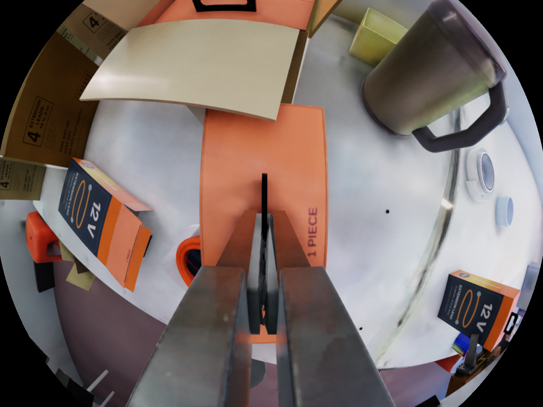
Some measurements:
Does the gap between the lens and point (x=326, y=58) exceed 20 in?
Nope
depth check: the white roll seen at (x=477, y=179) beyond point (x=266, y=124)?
Yep
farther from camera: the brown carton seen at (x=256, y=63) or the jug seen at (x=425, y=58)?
jug
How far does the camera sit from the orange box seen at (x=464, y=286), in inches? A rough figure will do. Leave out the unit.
8
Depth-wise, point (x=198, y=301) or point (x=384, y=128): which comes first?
point (x=198, y=301)
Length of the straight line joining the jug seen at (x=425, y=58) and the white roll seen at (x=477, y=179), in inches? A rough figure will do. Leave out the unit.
13
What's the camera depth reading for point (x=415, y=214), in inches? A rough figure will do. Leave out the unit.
10
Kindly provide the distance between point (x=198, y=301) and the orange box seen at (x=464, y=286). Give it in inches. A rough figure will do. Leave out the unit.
18
